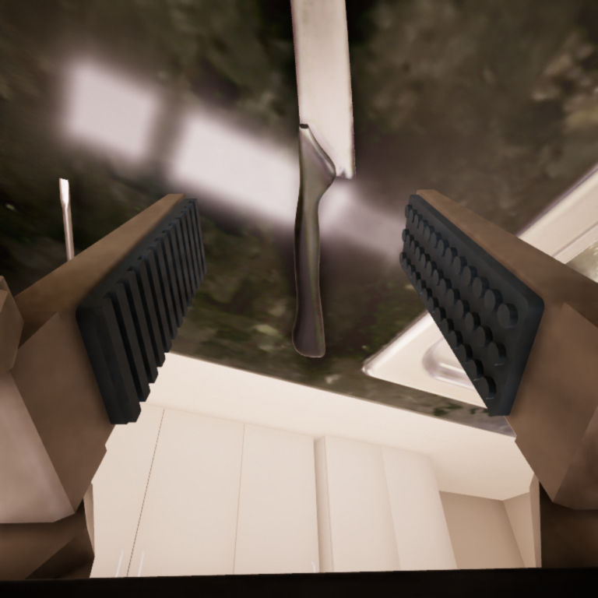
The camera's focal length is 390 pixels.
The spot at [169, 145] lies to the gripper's left.
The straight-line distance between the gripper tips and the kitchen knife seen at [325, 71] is 58 millimetres.
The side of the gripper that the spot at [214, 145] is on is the left.
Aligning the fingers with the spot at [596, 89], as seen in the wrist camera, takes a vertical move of 32 millimetres up.
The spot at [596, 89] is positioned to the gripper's right.
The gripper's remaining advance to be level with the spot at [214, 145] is 55 millimetres.
